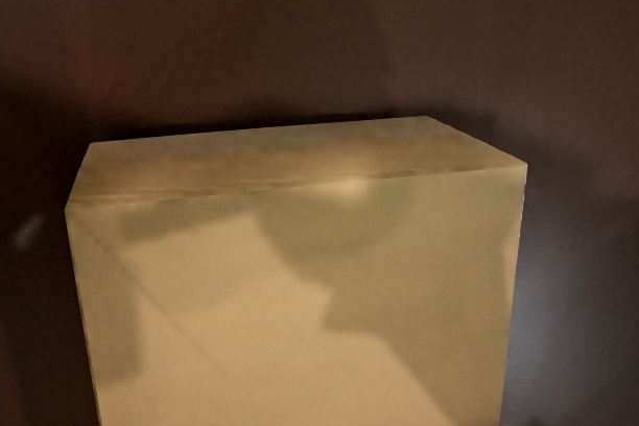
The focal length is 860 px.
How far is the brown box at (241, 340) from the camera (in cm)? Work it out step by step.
True size ≈ 8.3 cm
Edges: (85, 340), (508, 340)
Apparent size = 508 − 85 = 423 px
Distance = focal length × true size ÷ apparent size = 860 × 8.3 ÷ 423 = 16.9 cm
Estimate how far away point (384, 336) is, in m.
0.17
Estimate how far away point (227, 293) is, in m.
0.15
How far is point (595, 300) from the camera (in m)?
0.24
